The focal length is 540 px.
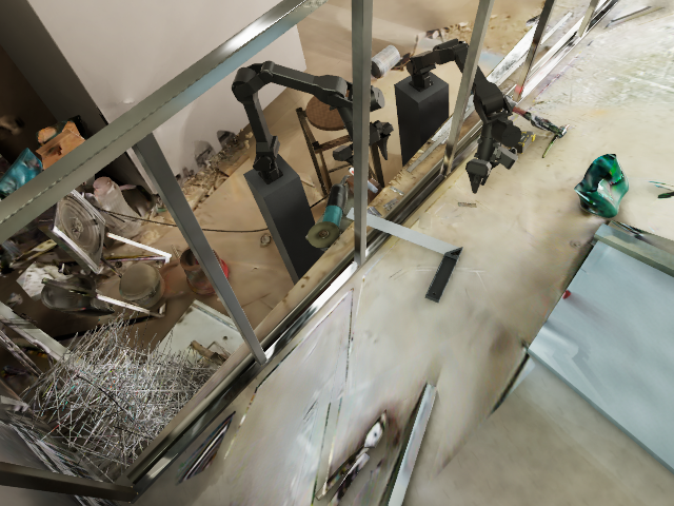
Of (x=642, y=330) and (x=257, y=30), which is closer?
(x=257, y=30)

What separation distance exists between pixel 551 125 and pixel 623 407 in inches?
34.64

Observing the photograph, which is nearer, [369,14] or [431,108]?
[369,14]

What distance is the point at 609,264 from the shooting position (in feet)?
4.47

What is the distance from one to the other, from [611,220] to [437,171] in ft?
1.67

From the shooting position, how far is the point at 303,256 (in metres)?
2.06

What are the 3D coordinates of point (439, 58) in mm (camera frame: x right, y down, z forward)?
(297, -561, 1541)

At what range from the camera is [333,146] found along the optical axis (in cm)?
214.1

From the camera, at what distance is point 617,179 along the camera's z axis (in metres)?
1.48

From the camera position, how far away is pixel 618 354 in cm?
122.7

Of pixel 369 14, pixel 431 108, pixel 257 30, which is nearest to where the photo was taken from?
pixel 257 30

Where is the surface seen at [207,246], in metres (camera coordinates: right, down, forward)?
(-0.197, -0.011, 0.831)

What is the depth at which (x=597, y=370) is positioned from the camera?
3.988 ft

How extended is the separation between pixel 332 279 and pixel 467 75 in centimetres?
62.8

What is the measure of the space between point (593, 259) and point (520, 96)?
2.115ft

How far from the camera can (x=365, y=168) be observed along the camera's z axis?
1.11 meters

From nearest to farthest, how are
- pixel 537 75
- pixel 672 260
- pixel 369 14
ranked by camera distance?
pixel 369 14
pixel 672 260
pixel 537 75

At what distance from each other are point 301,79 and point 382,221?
449 mm

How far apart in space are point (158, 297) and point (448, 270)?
4.988 feet

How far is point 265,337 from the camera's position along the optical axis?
1407mm

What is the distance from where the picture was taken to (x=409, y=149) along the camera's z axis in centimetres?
214.1

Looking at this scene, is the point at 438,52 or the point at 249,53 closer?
the point at 249,53

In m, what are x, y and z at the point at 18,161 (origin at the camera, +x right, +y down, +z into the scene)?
(-1.186, -0.340, 2.053)
